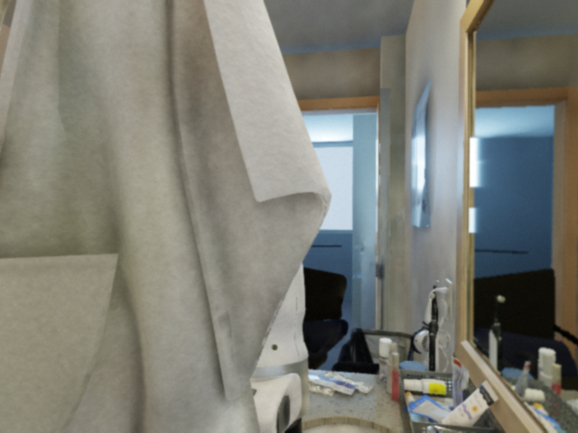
the white squeeze tube located at <470, 414> → the small white container located at <433, 384> length: 7.5 in.
the white squeeze tube located at <470, 414> depth from viewpoint: 25.0 in.
farther from camera (the electric toothbrush located at <435, 345> vs pixel <56, 342>): The electric toothbrush located at <435, 345>.
pixel <229, 145> distance from lens: 6.8 in.
depth reading for the small white container located at <433, 384>: 32.4 in.
pixel <444, 398> camera distance: 33.0 in.
Euclidean distance pixel <106, 21> to the electric toothbrush located at <435, 345>: 37.6 in.
